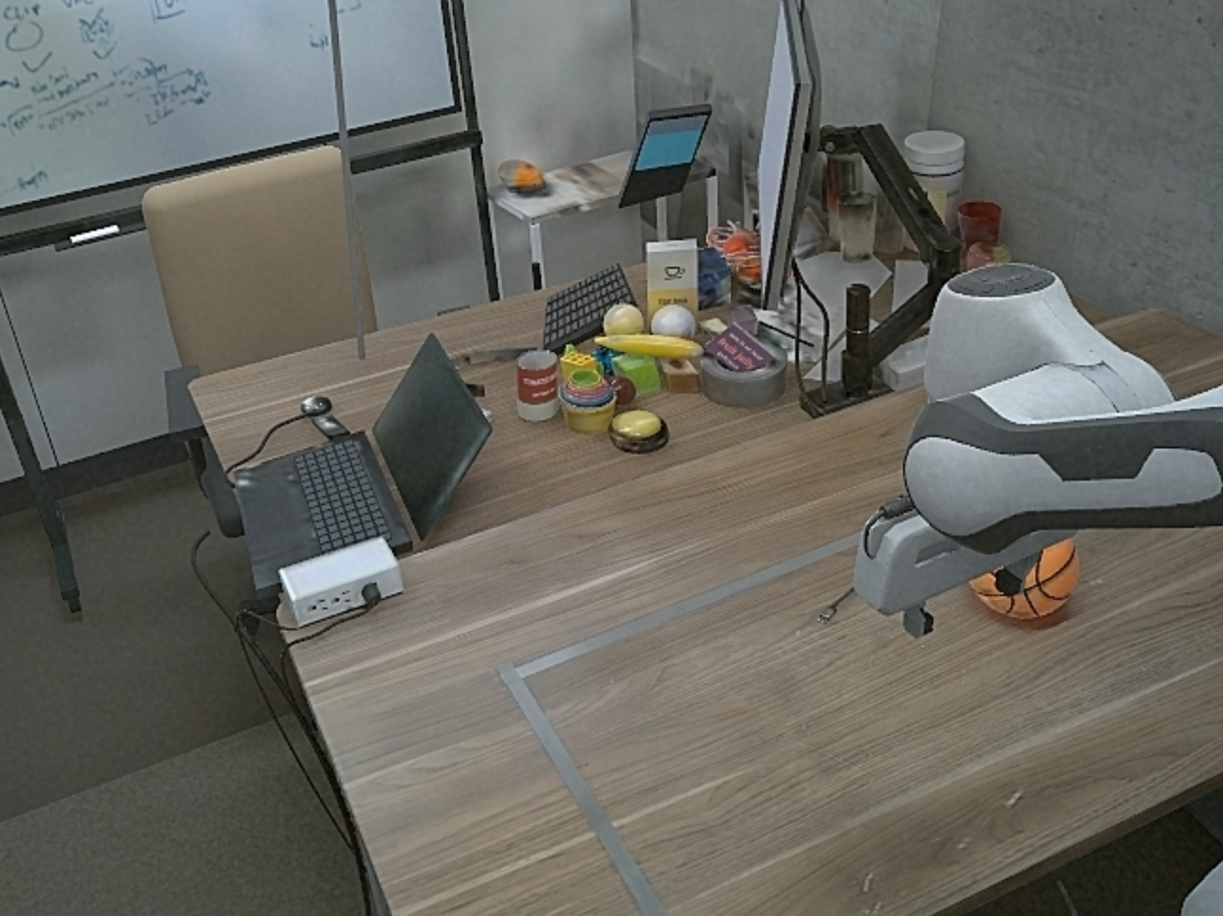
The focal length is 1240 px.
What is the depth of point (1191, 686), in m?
1.303
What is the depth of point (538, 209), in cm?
301.9
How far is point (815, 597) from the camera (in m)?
1.484
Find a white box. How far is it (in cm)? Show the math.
Location: (339, 595)
Edges: (287, 599), (397, 563)
Size in the image = √((397 − 287)² + (599 − 563)²) = 116 px
Real size ≈ 14.1 cm
Distance = focal length × real size / size in the image = 1240 × 14.1 / 116 = 150.7 cm
